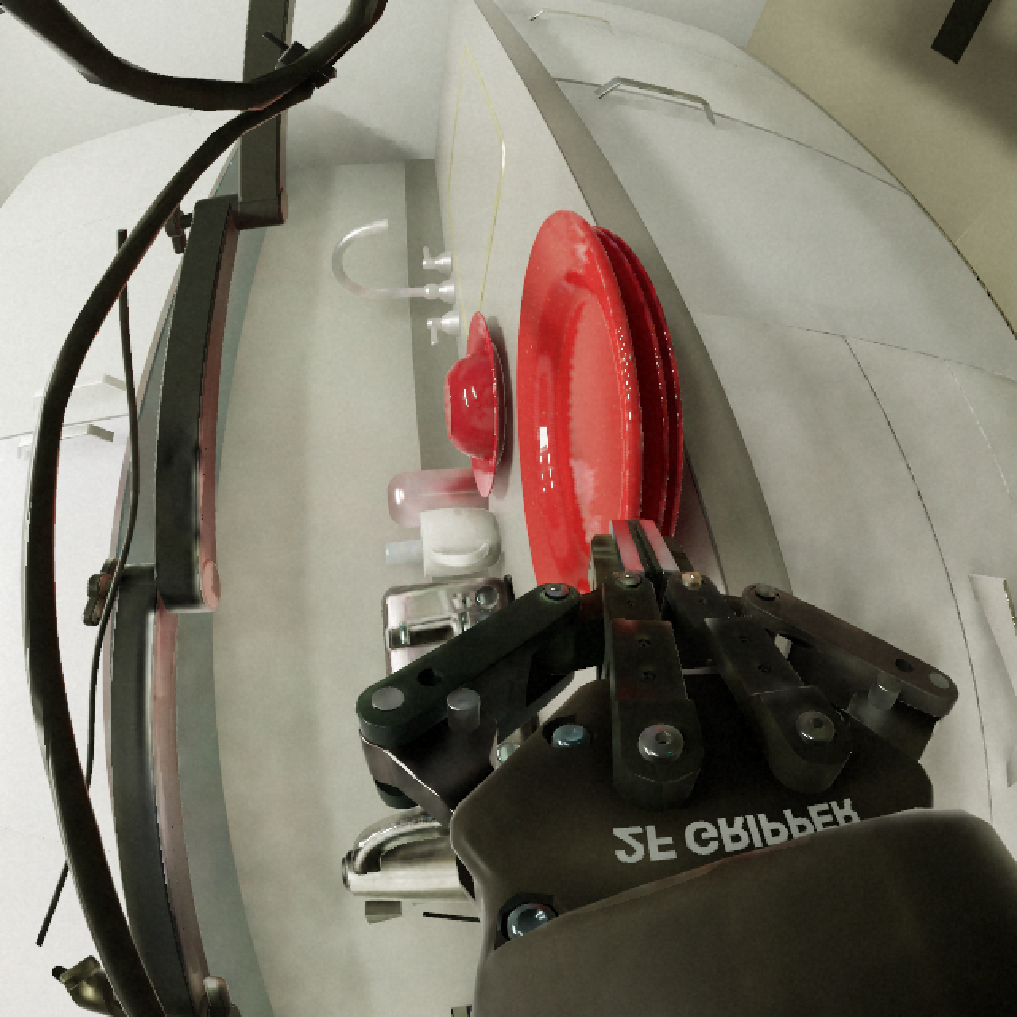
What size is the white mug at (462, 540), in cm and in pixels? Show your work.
Actual size ≈ 11.2 cm
Opposite edges: (421, 544), (500, 537)
Size in pixels = √((500 - 421)² + (544 - 537)²) = 79 px
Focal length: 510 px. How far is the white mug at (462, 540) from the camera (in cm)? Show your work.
Depth = focal length · actual size / size in pixels = 510 · 11.2 / 79 = 72.3 cm
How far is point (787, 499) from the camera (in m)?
0.265
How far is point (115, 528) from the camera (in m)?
0.480
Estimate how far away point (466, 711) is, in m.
0.082
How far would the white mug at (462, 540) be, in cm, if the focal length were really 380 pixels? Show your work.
Depth = focal length · actual size / size in pixels = 380 · 11.2 / 79 = 53.9 cm
